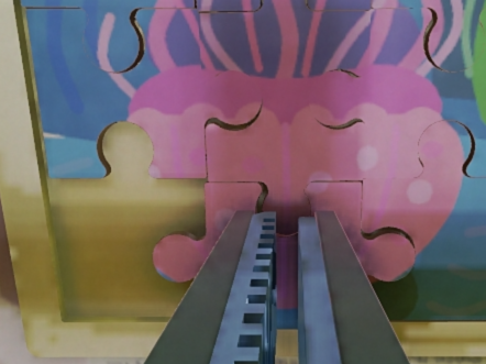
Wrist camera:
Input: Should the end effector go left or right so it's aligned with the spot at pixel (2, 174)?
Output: The answer is left.
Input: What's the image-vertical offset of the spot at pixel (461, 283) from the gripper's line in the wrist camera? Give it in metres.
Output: About 0.004 meters down.
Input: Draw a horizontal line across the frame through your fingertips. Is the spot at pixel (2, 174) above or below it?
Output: In the frame, the spot at pixel (2, 174) is above the fingertips.
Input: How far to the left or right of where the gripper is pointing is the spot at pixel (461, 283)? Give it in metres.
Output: 0.035 meters to the right to line up with the spot at pixel (461, 283).
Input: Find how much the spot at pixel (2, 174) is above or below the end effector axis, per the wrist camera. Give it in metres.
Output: Nudge it 0.018 meters up.
